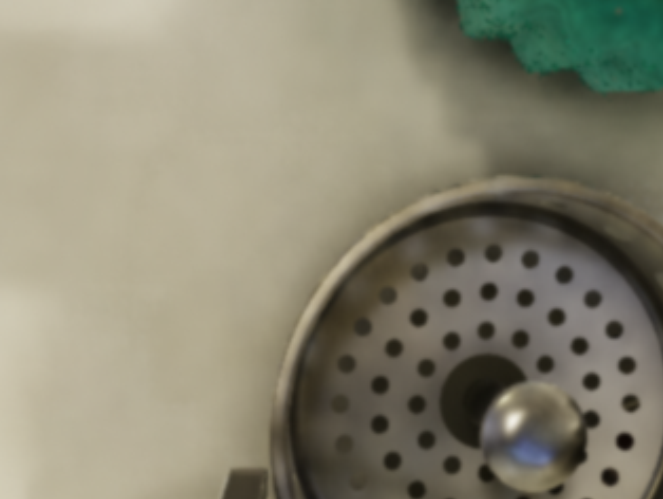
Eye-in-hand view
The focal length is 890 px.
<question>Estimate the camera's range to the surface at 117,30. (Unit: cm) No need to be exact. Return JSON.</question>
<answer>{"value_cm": 17}</answer>
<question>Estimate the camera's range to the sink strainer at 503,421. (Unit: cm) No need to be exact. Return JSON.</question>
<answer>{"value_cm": 14}</answer>
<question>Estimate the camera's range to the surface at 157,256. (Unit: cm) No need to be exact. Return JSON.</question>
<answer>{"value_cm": 17}</answer>
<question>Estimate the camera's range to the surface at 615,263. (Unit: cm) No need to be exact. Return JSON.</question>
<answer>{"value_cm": 16}</answer>
